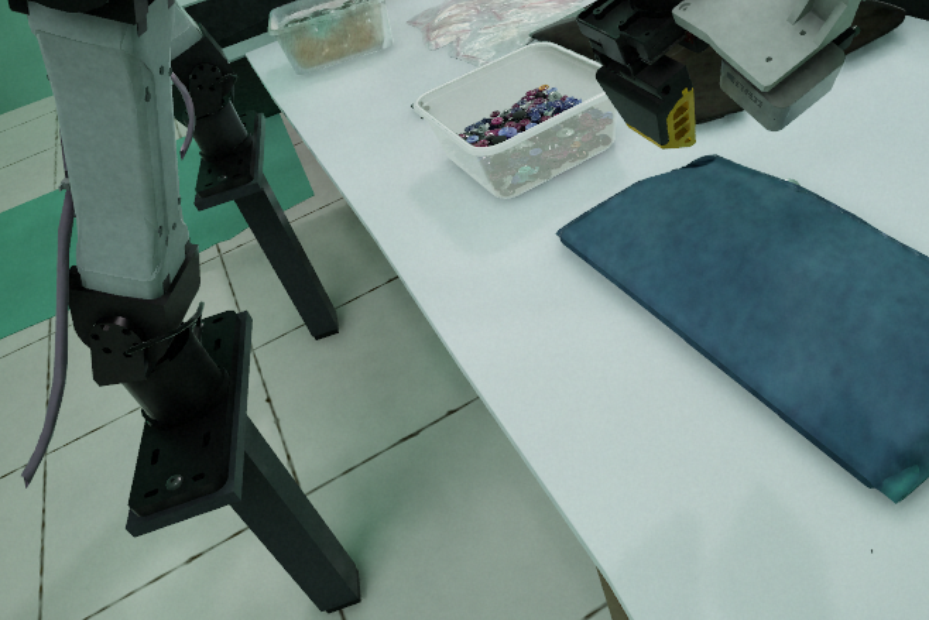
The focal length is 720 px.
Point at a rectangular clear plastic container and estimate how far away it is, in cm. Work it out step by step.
Position in the image: (333, 40)
Edges: (279, 44), (386, 9)
Size in pixels = √((386 - 279)² + (44 - 9)²) = 113 px
Real size ≈ 17.1 cm
Depth = focal length × real size / size in pixels = 720 × 17.1 / 113 = 109.0 cm
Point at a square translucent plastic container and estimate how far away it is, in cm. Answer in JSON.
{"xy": [527, 72], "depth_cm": 84.4}
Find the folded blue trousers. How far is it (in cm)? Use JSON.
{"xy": [901, 403], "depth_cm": 42.6}
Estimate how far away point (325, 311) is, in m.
1.11
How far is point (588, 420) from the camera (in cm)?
50.3
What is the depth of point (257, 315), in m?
1.23
